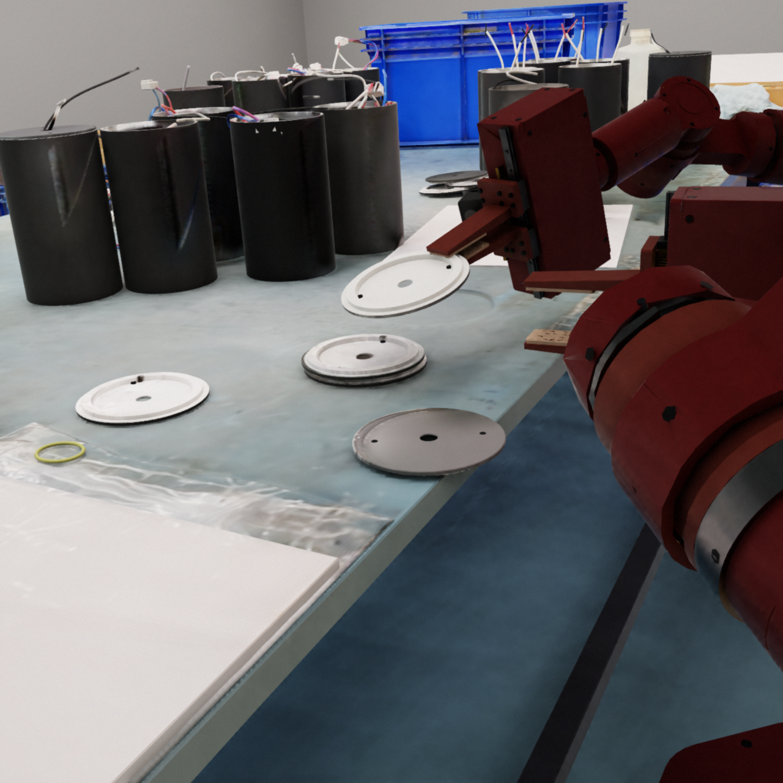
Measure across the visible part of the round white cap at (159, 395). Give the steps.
Real size: about 9.3 cm
Edges: (75, 410), (209, 387)
Size in the image = sqrt((209 - 75)^2 + (410 - 387)^2) = 136 px
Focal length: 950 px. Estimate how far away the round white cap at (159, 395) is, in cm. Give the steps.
Distance = focal length * real size / size in the image = 950 * 9.3 / 136 = 65.0 cm
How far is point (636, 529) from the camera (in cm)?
206.4
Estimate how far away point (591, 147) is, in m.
0.729
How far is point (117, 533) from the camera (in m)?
0.492
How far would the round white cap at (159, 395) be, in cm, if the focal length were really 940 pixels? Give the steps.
Distance = focal length * real size / size in the image = 940 * 9.3 / 136 = 64.3 cm
